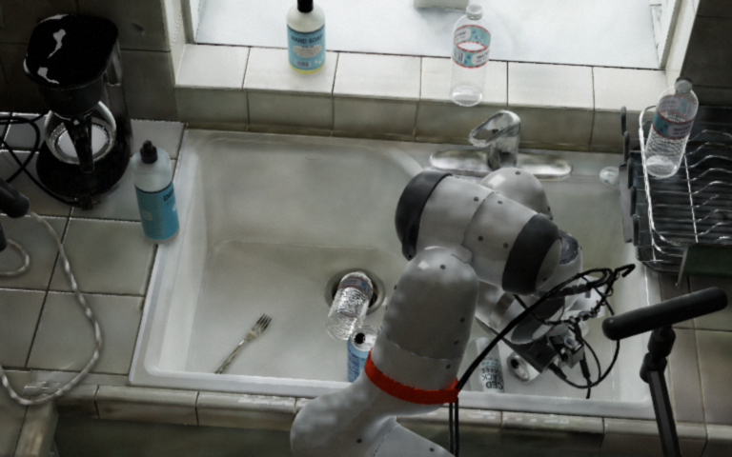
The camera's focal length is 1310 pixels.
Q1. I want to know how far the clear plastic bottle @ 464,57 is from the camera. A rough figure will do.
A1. around 2.2 m

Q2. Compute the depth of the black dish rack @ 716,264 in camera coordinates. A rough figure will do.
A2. around 2.1 m

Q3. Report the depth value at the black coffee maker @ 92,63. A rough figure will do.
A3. around 2.1 m

